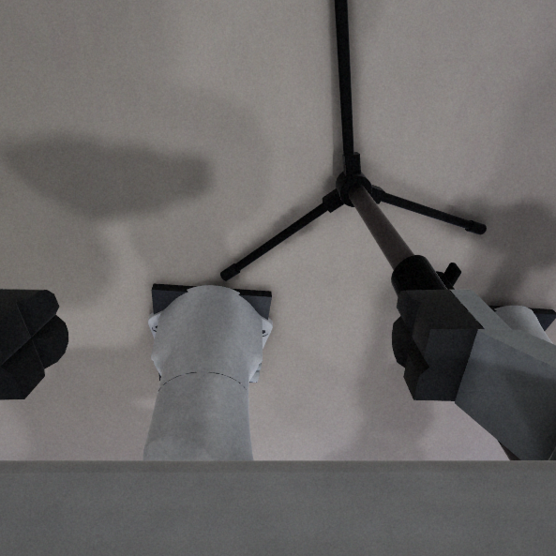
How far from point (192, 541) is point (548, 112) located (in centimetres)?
53.2

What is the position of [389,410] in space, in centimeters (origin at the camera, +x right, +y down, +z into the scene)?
(24.5, 29.0, 73.9)

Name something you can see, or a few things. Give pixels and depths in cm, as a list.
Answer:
- dark tripod (406, 269): 24.3 cm

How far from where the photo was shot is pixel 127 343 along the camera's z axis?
1.831 feet

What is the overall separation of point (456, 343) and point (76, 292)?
535 millimetres

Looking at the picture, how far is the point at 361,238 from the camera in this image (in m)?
0.472

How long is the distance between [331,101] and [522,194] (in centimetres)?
29.6

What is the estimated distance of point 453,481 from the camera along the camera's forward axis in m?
0.027

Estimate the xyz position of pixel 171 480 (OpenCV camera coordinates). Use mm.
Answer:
(-9, 16, 28)

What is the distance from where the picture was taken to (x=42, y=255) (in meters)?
0.451

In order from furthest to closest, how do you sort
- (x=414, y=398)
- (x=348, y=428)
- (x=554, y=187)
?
(x=348, y=428) > (x=554, y=187) > (x=414, y=398)

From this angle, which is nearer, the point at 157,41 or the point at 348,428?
the point at 157,41

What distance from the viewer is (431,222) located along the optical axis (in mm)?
465

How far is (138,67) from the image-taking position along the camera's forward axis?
1.102ft

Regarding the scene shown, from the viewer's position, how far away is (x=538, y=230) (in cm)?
48.6

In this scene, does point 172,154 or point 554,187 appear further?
point 554,187

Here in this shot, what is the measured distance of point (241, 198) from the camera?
424 millimetres

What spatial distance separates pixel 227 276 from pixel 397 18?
1.133 ft
